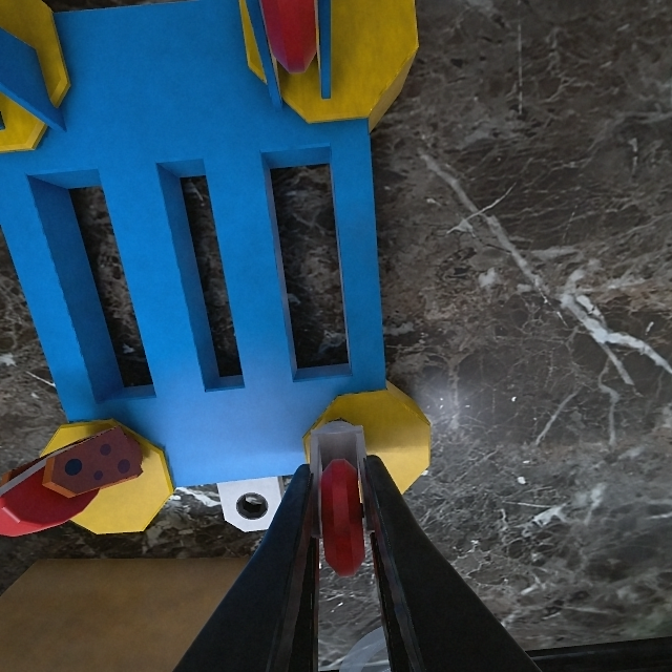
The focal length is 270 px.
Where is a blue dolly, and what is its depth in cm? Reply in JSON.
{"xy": [188, 81], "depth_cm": 8.9}
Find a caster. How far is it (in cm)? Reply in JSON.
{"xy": [337, 476], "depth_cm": 7.9}
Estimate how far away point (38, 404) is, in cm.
13.2
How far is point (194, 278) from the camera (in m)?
0.113
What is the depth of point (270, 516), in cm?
13.0
